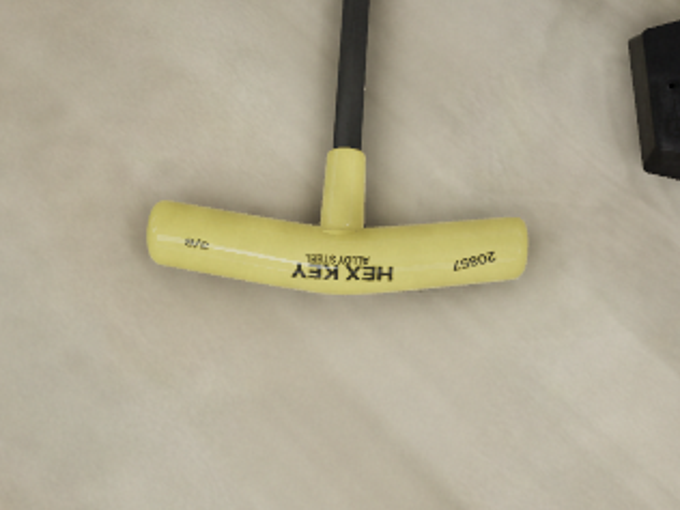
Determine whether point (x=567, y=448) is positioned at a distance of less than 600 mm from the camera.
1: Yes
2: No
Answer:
1
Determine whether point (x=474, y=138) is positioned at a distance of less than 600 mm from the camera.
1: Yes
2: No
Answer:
1
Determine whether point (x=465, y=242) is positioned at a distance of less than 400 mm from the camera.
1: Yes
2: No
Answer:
1
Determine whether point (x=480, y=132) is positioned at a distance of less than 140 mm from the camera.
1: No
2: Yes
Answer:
1
